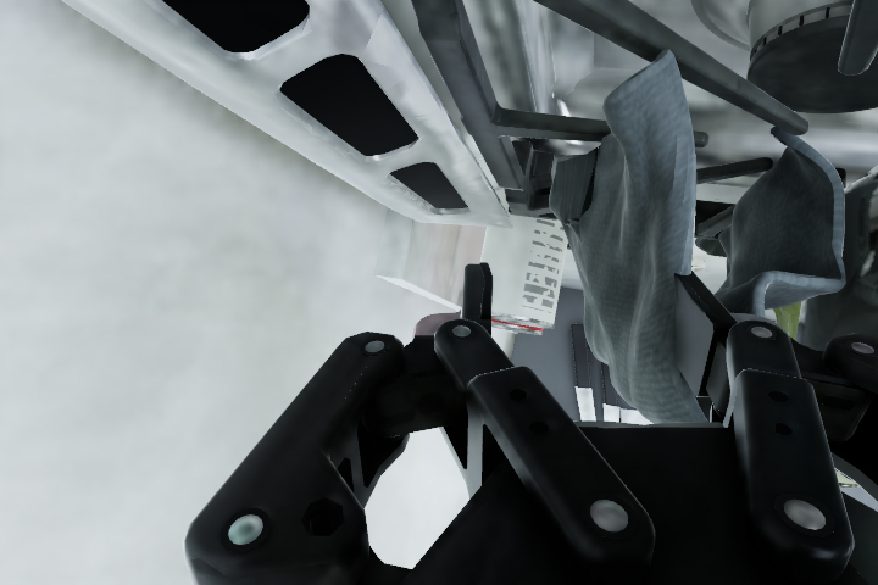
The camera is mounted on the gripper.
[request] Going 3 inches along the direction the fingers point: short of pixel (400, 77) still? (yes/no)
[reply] No.
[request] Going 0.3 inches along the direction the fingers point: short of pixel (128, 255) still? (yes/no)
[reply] Yes.
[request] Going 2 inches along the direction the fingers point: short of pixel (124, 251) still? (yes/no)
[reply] No.
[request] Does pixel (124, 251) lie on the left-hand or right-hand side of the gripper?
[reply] Left.
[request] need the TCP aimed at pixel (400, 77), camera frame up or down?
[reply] Up.
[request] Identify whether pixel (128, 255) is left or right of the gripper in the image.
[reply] Left.
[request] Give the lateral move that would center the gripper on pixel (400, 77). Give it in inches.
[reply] Left 2.1 inches.
